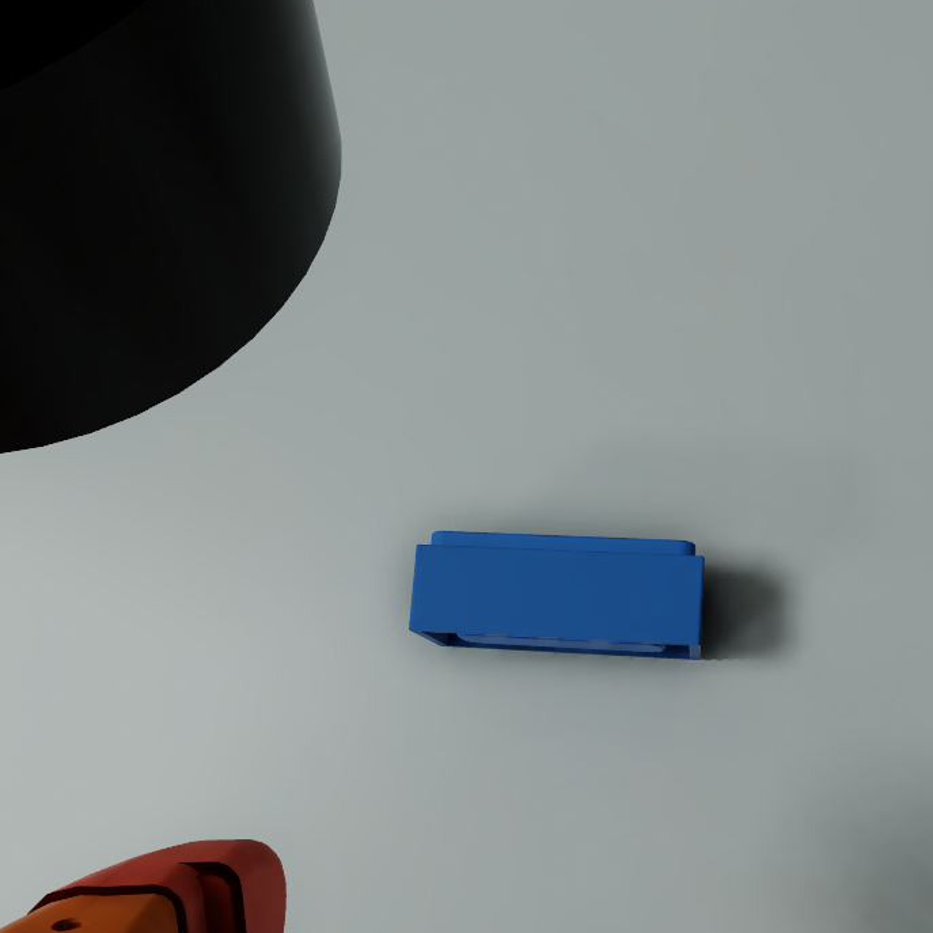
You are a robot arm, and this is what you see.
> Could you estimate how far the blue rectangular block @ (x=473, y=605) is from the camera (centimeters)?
12.3 centimetres
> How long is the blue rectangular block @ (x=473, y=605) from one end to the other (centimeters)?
3.2 centimetres
